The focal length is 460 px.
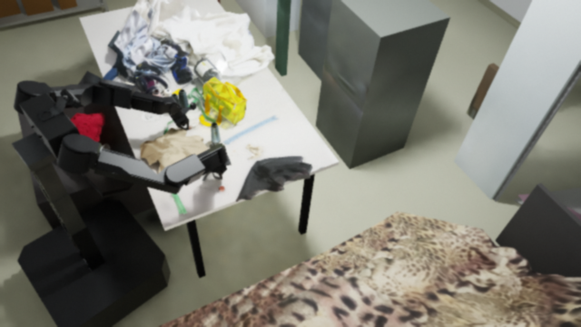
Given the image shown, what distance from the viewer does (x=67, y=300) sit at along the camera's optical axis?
7.678 ft

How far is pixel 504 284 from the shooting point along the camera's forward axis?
235.6 cm

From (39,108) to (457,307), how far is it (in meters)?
2.096

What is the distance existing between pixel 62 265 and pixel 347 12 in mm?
2108

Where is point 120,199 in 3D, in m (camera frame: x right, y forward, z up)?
(-1.035, 2.811, -0.218)

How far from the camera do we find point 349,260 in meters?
2.460

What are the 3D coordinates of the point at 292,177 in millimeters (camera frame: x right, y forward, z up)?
(11, 2251, -69)

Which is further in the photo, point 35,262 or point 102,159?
point 35,262

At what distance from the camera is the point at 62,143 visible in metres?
1.691

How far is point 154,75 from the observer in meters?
2.645

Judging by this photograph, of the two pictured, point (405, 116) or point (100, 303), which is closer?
point (100, 303)

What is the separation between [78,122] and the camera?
2658 mm

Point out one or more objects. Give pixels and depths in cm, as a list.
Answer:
- pale blue patterned garment [132, 44]: 267.3 cm
- light blue zipper [252, 128]: 248.2 cm
- clear yellow bag [233, 113]: 242.2 cm
- black cloth [293, 167]: 228.6 cm

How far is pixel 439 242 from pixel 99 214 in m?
1.935

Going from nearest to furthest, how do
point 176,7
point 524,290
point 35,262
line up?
point 524,290 → point 35,262 → point 176,7

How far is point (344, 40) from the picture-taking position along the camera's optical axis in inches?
110.41

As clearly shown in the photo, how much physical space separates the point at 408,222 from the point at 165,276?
54.96 inches

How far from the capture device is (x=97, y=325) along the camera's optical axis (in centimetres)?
236.9
